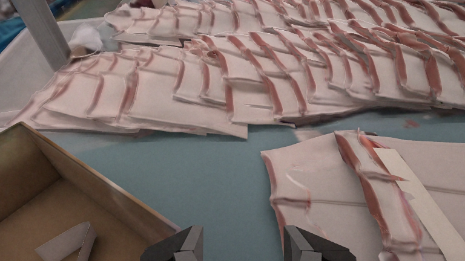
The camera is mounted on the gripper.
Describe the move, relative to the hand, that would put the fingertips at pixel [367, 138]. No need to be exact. The fingertips need to go 21 centimetres to the right, 7 centimetres up and 25 centimetres forward.
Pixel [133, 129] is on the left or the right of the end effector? My answer: left.
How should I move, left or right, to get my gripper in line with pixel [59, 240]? Confirmed: left.
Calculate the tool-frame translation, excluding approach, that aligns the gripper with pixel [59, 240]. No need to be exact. To center pixel [59, 240] on the tool axis, the gripper moves 20 centimetres to the left and 5 centimetres down.
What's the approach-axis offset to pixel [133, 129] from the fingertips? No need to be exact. Around 28 centimetres to go.
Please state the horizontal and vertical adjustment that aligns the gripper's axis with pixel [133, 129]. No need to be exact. The alignment correction needed for pixel [133, 129] in the tool frame is 18 centimetres to the left and 9 centimetres up.
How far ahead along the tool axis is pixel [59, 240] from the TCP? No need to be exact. 14 centimetres along the approach axis.
